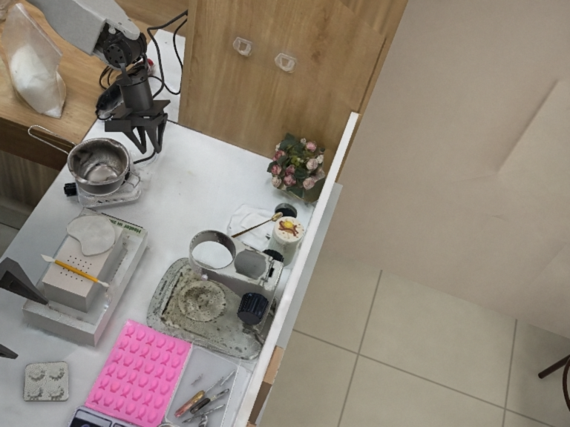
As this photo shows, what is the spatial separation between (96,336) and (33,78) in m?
0.65

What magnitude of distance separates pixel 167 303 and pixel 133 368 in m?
0.15

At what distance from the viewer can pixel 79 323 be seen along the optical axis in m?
1.35

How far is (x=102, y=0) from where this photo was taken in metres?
1.36

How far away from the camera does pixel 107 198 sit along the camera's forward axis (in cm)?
158.1

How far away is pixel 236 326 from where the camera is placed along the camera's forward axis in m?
1.47

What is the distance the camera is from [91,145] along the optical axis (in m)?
1.56

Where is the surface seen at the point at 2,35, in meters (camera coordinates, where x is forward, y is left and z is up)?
(1.742, 0.678, 0.429)

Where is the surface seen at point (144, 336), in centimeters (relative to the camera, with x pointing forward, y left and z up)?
(143.7, 27.9, -24.5)

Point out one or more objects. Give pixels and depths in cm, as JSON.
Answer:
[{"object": "green jar", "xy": [287, 234], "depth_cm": 152.1}, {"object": "steel pot", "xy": [94, 155], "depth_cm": 158.4}, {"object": "grey kidney-shaped slab", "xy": [95, 242], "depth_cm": 137.5}, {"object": "pink artificial flowers", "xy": [296, 181], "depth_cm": 166.7}, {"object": "clear tray", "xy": [203, 363], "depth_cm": 143.1}, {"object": "grey microscope stand", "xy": [245, 302], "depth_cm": 133.5}]

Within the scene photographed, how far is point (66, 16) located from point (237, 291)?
0.60m

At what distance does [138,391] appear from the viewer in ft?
4.50

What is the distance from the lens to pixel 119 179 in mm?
1505

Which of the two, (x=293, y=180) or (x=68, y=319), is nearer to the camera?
(x=68, y=319)

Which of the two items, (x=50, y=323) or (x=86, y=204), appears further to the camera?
(x=86, y=204)

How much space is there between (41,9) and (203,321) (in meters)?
0.68

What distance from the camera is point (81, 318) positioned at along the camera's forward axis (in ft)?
4.47

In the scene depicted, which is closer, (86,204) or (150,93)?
(150,93)
